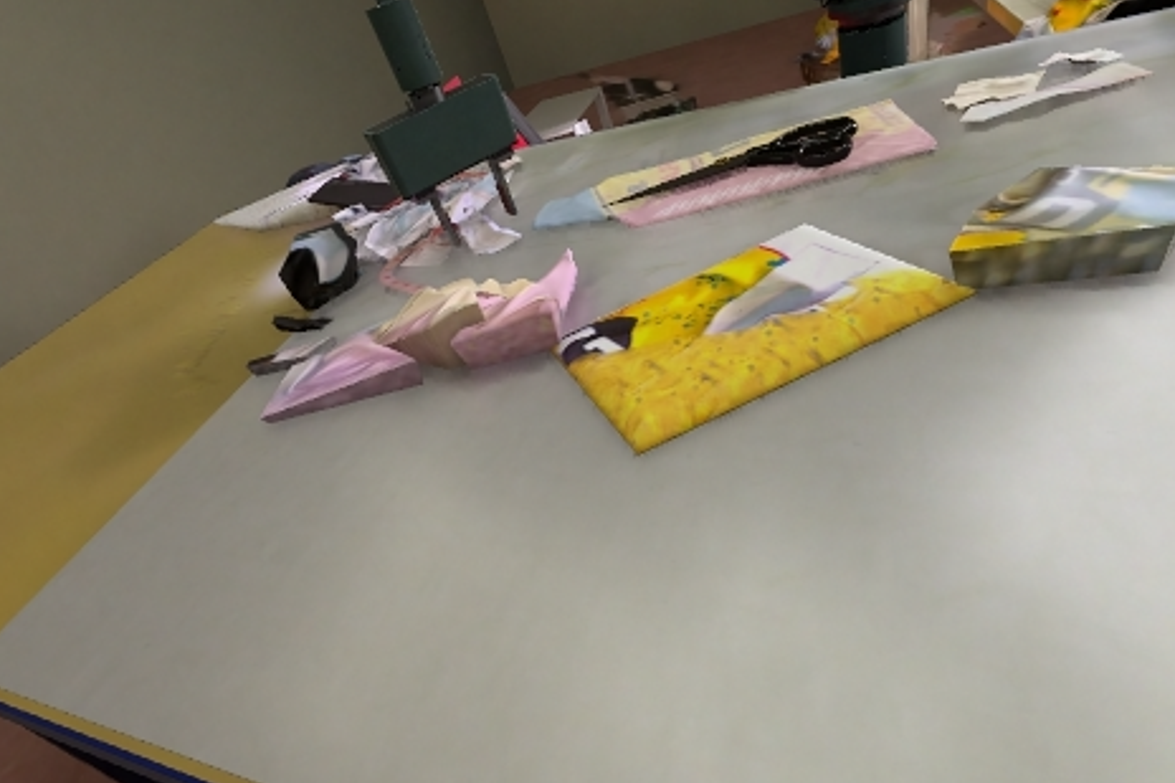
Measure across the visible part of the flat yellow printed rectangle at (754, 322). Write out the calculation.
Real size ≈ 25.2 cm
Endpoints: (590, 400), (891, 257)
Size in pixels = sqrt((891 - 590)^2 + (400 - 257)^2) = 333 px
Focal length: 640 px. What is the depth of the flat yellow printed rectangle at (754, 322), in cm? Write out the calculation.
Distance from the camera = focal length * real size / size in pixels = 640 * 25.2 / 333 = 48.4 cm
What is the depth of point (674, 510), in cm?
37.6
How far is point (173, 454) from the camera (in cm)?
62.1
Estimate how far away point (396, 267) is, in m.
0.82
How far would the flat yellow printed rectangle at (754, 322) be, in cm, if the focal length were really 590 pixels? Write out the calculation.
Distance from the camera = focal length * real size / size in pixels = 590 * 25.2 / 333 = 44.6 cm
